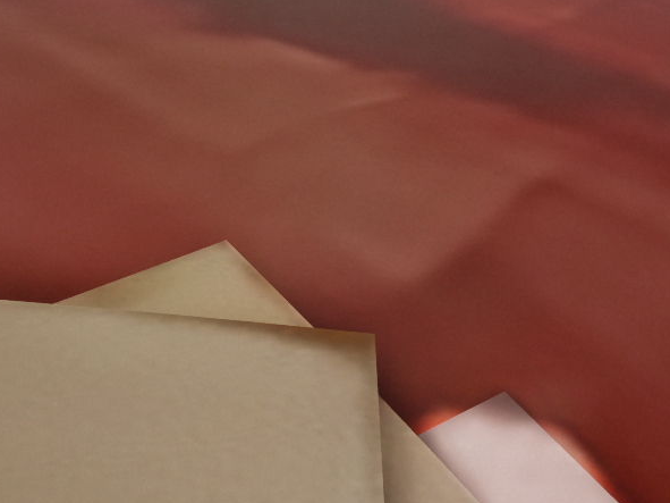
Question: Guess how far the point at x=448, y=227 is from the lens.
a: 53.4 cm
b: 21.9 cm
c: 34.2 cm
d: 14.0 cm
Answer: d

Question: distance camera the point at x=509, y=491
a: 14.7 cm
b: 8.9 cm
Answer: b

Question: For this image, determine the depth of the point at x=537, y=199.
a: 32.9 cm
b: 15.2 cm
Answer: b

Question: How much distance separates the camera from the point at x=361, y=476?
a: 7.7 cm
b: 5.3 cm
c: 15.9 cm
d: 11.0 cm
Answer: a

Question: Estimate depth: the point at x=373, y=386.
a: 8.9 cm
b: 6.0 cm
Answer: a

Question: How much distance separates the camera from the point at x=32, y=451?
a: 7.7 cm
b: 4.9 cm
Answer: a

